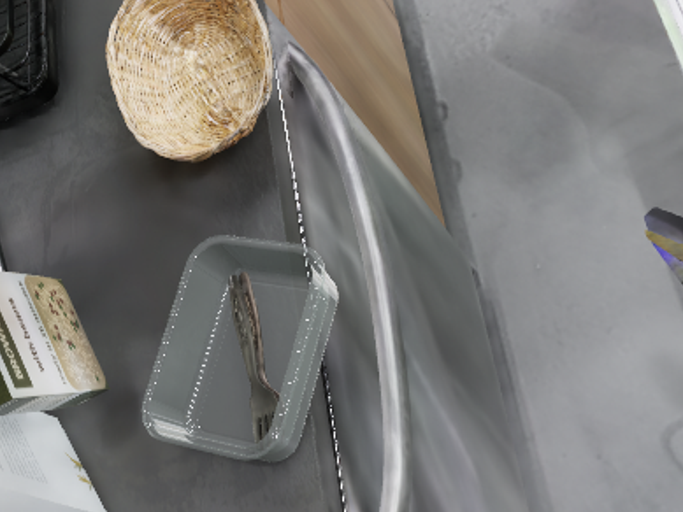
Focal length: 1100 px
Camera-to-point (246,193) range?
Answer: 99.5 centimeters.
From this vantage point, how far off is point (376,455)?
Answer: 99.7 centimeters.
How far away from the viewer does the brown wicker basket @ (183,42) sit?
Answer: 108.9 centimeters.
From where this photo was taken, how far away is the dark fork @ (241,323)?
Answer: 92.5 centimeters.
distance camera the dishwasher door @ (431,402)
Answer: 122.8 centimeters.
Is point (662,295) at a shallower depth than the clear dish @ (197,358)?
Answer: No.
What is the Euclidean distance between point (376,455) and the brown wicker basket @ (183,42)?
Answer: 44.5 centimeters.
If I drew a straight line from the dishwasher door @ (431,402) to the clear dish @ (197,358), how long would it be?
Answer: 38.0 centimeters.
